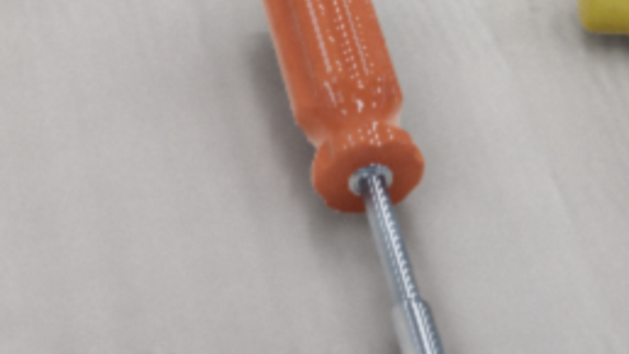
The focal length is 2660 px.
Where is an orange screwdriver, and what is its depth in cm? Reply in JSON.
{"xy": [342, 98], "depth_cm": 70.0}
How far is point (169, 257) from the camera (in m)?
0.69
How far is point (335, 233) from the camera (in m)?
0.70
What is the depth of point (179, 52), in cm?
75.3
